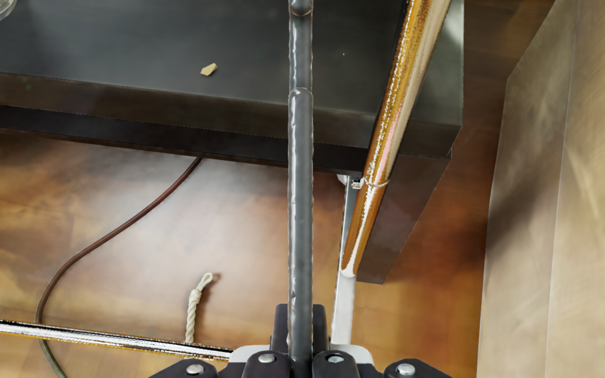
Prompt: Which sits in front relative to the camera, the clothes rack @ 410,55 or the black hanger @ 301,238?
Response: That would be the black hanger.

Prompt: For the spot at pixel 528,148 and the spot at pixel 232,262, which is farther from the camera?
Response: The spot at pixel 232,262, by depth.

Prompt: From the camera's viewpoint, is the spot at pixel 558,229 closer in than the rope @ 193,298? Reply YES or NO.
Response: YES

Prompt: At what distance from the camera does the spot at pixel 273,61 appear, in inches? No need to be exact.
Response: Depth: 17 in.

Prompt: I need the actual distance from the black hanger @ 301,238 to the rope @ 193,298, not the on-screen one. [inches] No need to be exact.
Response: About 26 in apart.

Prompt: Estimate the depth separation of the spot at pixel 206,263 relative to the spot at pixel 541,226. [inches] No need to be exact.
Response: Something like 9 in.

Prompt: Let me know whether the spot at pixel 460,36 is farther from the camera than 40 in. Reply YES or NO.
Response: NO

